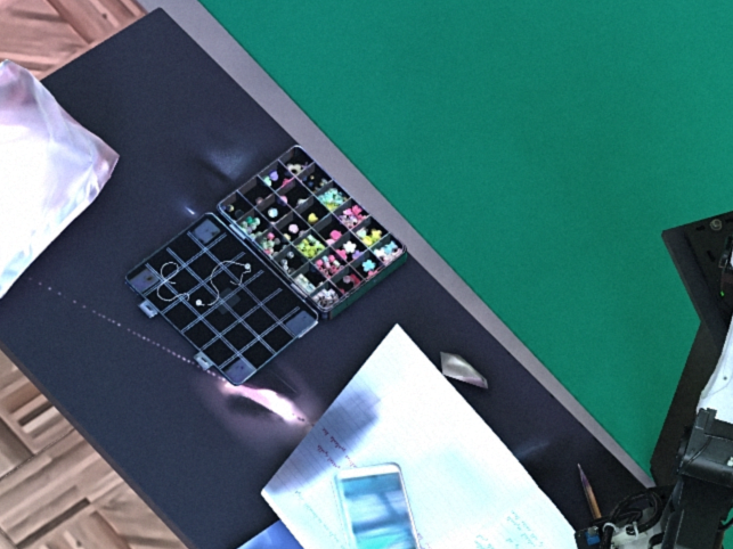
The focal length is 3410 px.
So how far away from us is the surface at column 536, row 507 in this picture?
Close to 350 cm.
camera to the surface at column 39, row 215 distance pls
I'd say 359 cm.
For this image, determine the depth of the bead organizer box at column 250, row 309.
I'd say 363 cm.
